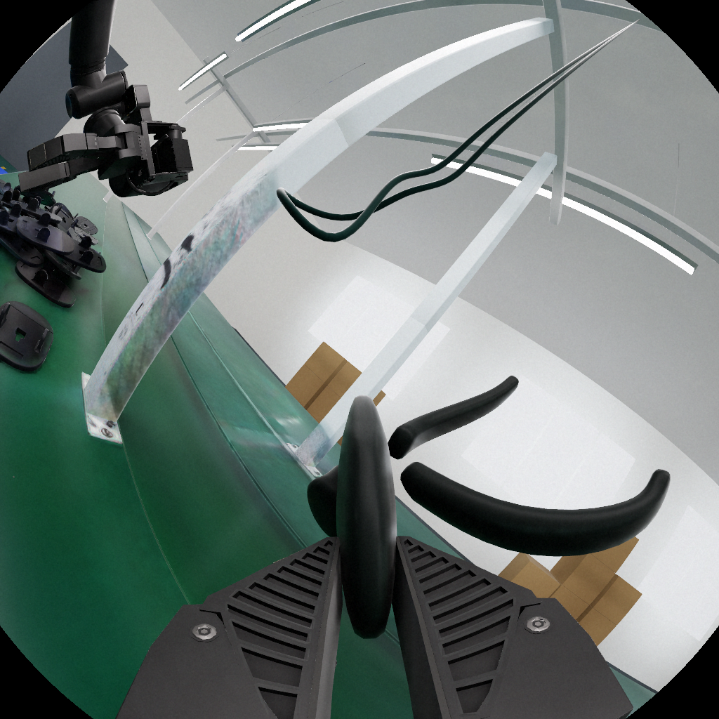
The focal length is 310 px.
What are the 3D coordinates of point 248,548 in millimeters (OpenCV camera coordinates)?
(-119, 204, 275)

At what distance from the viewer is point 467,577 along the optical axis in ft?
0.19

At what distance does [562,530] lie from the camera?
0.07m

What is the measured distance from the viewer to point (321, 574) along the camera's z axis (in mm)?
62

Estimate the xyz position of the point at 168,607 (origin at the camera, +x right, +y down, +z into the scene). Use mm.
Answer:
(-134, 174, 137)

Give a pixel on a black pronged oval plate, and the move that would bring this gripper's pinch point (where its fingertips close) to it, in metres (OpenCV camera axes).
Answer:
(358,506), offset (-0.003, -0.029, -0.007)

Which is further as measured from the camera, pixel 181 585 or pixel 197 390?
pixel 197 390

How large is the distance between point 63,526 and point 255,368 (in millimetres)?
1033

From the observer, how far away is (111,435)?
0.778 ft

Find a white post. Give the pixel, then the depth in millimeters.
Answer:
(175, 291), 248 millimeters

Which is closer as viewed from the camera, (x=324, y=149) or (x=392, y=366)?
(x=324, y=149)

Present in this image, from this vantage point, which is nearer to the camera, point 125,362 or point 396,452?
point 396,452

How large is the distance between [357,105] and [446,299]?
1.559ft

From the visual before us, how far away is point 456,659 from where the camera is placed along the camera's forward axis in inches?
1.22

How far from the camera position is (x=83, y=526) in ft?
0.44

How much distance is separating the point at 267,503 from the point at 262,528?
67 millimetres

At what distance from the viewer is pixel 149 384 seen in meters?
0.40

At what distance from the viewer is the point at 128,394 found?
257 mm

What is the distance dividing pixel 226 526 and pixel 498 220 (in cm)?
84.8
